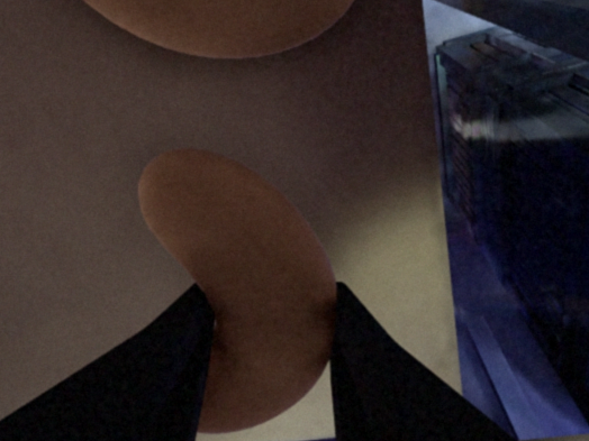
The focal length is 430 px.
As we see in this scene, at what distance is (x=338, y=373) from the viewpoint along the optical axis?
0.105 meters

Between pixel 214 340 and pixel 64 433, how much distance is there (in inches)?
2.51

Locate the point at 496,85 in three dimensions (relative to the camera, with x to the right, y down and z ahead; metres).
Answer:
(0.273, -0.185, 0.608)

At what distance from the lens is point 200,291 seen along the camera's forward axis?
0.102 m

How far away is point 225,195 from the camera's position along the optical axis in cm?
8.6

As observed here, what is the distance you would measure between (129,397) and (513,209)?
702 mm

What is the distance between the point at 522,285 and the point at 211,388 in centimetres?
70.7

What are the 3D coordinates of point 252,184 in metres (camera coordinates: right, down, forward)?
(-0.009, -0.008, 0.090)

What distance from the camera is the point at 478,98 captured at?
0.696m

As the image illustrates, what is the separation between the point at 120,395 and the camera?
6.1 centimetres

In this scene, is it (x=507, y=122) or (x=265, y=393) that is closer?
(x=265, y=393)

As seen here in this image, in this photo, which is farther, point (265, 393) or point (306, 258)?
point (265, 393)

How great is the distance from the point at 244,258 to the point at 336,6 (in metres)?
0.058

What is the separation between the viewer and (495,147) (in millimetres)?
641

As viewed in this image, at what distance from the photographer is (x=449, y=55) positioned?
768 millimetres

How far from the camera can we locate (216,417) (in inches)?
4.86

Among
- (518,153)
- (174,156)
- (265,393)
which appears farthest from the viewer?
(518,153)
